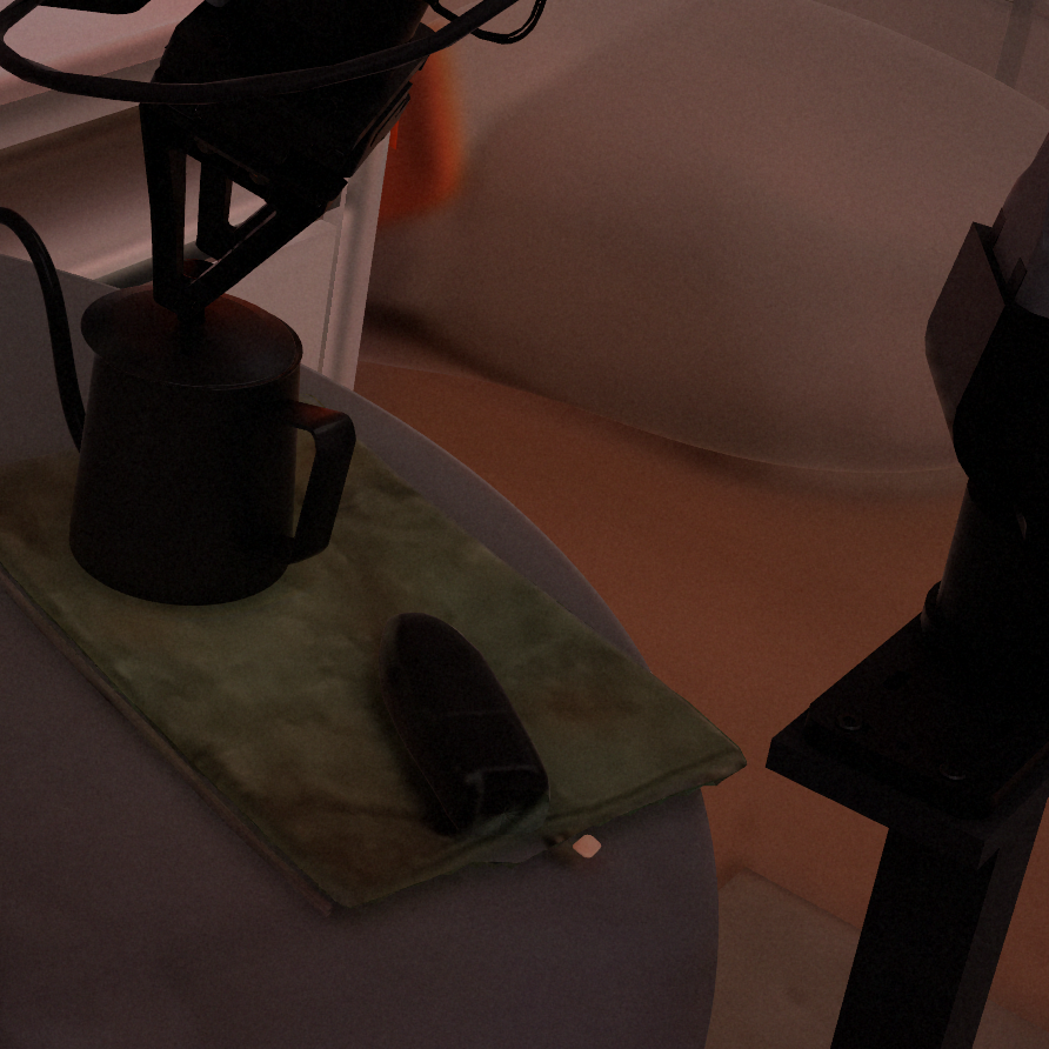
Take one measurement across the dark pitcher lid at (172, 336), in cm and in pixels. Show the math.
Physical size ≈ 7.4 cm
Endpoints: (79, 326), (296, 351)
Size in pixels = √((296 − 79)² + (351 − 326)²) = 218 px
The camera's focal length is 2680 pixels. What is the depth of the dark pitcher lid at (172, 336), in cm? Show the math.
Distance = focal length × physical size / size in pixels = 2680 × 7.4 / 218 = 91.0 cm
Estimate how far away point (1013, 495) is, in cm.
88.8
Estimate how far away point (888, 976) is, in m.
1.018
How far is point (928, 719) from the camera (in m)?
0.906
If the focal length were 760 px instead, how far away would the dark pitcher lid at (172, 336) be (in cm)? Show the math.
Distance = focal length × physical size / size in pixels = 760 × 7.4 / 218 = 25.8 cm
